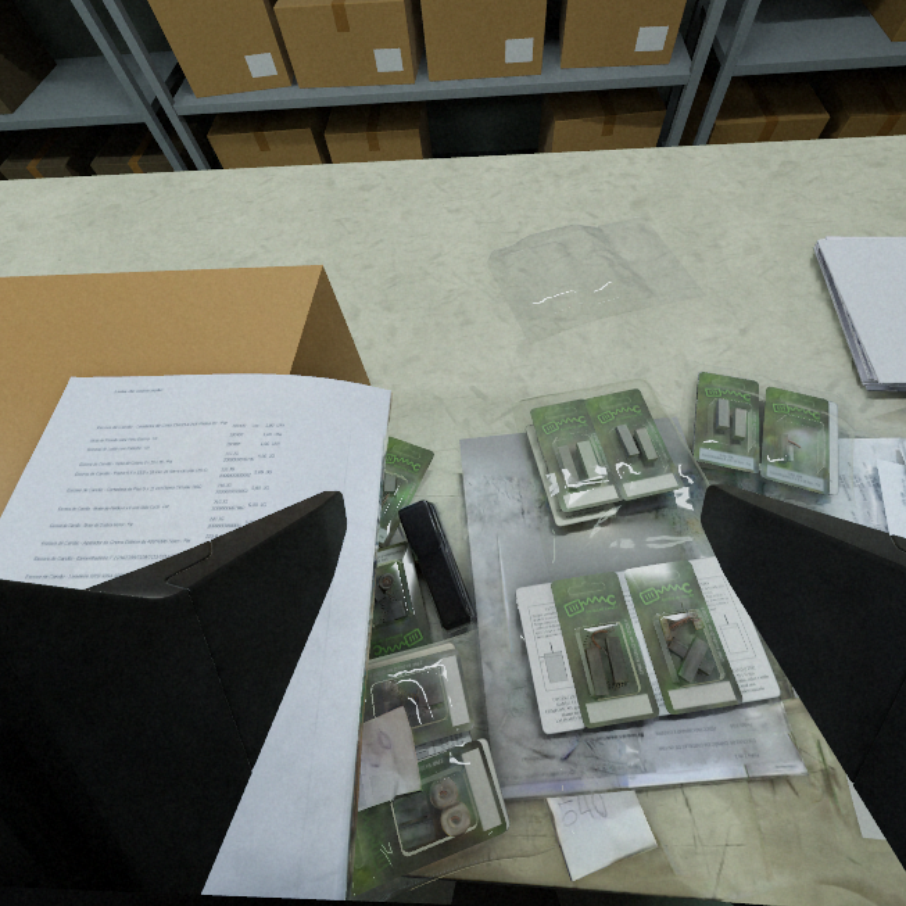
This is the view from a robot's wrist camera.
I'm trying to aim at the green blister card located at x=618, y=701 — tell me the sideways and up/down shift. -> right by 9.3 cm, down by 22.8 cm
How far are the fingers' ends from pixel x=149, y=393? -> approx. 28.5 cm
In the photo, does pixel x=676, y=382 appear to the left of the hand? True or false? -> false
